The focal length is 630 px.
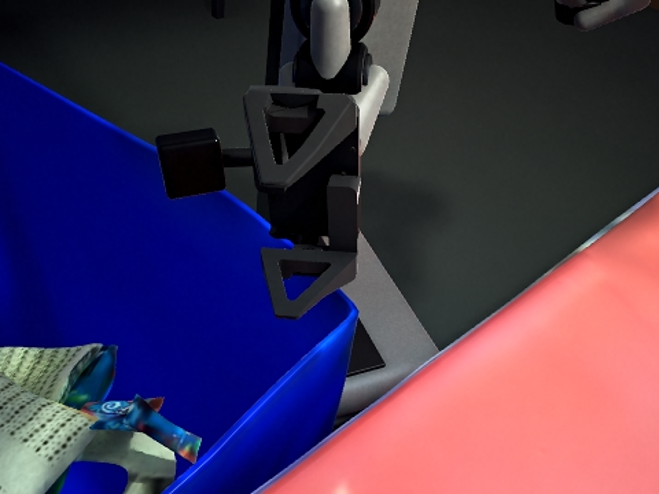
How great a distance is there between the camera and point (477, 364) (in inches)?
22.70

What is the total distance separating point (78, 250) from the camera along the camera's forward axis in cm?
98.4

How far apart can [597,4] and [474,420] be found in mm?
708

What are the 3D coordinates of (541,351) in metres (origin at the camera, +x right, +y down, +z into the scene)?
(0.204, 0.101, 0.599)

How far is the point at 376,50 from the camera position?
2.856ft

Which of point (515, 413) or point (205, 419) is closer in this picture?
point (515, 413)

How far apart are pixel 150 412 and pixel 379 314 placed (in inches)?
27.67

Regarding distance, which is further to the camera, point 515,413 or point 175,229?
point 175,229

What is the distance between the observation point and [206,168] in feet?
1.456

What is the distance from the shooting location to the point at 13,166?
3.189ft

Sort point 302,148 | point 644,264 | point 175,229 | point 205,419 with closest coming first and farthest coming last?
point 302,148
point 644,264
point 175,229
point 205,419

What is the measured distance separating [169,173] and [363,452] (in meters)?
0.257

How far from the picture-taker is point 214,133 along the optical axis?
1.450 feet

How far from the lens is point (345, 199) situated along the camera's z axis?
416 mm

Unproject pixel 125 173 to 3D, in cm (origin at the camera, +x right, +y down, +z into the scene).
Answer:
(-25.5, -9.2, 80.5)

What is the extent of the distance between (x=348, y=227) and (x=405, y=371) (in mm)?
814

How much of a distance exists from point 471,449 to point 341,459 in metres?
0.108

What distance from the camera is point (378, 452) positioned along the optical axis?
49.5 cm

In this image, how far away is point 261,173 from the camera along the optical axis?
334 mm

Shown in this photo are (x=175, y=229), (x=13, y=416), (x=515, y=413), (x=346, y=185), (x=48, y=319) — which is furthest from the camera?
(x=48, y=319)

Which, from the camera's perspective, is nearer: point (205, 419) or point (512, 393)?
point (512, 393)

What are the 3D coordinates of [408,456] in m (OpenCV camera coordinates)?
(0.062, 0.165, 0.496)

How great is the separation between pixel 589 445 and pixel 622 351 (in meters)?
0.130
